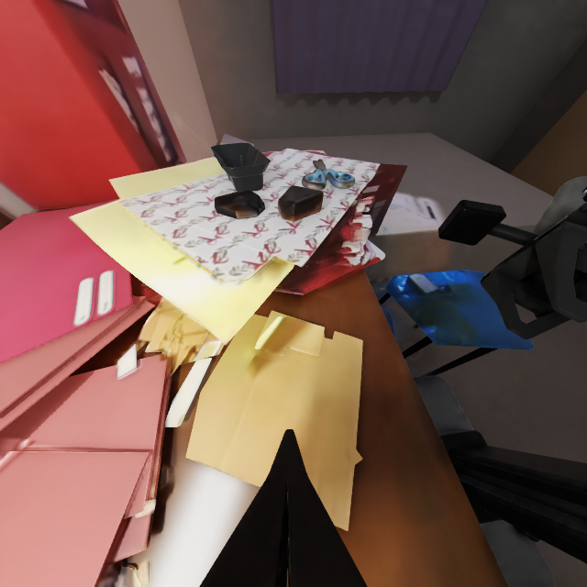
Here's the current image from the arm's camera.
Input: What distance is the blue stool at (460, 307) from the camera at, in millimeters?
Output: About 493 millimeters
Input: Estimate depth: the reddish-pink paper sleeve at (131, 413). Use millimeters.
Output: About 131 millimeters
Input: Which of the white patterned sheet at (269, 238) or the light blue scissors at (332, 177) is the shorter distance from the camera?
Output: The white patterned sheet
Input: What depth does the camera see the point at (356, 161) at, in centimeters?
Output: About 27.0 centimeters
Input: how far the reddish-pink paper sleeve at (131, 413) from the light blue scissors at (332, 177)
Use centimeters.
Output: About 30.5 centimeters
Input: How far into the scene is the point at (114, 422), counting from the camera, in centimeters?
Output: About 12.7 centimeters
